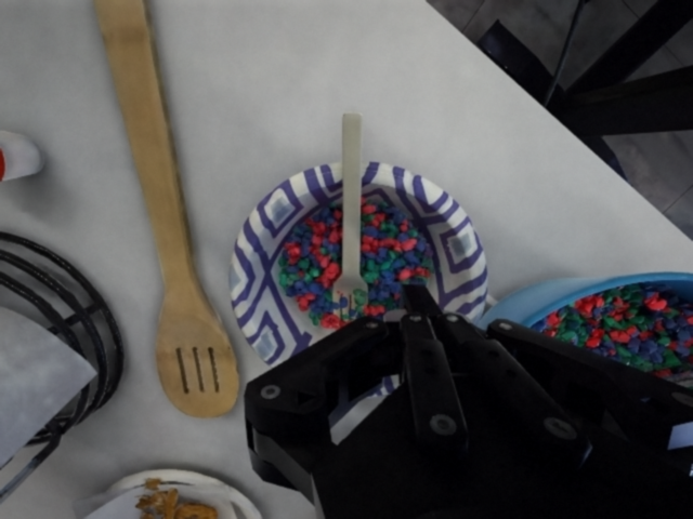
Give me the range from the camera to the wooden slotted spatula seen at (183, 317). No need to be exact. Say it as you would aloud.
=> Twenty-two centimetres.
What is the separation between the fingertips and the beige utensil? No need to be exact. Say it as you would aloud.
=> Six centimetres.
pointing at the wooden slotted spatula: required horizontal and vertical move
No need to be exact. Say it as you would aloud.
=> Fifteen centimetres left; three centimetres down.
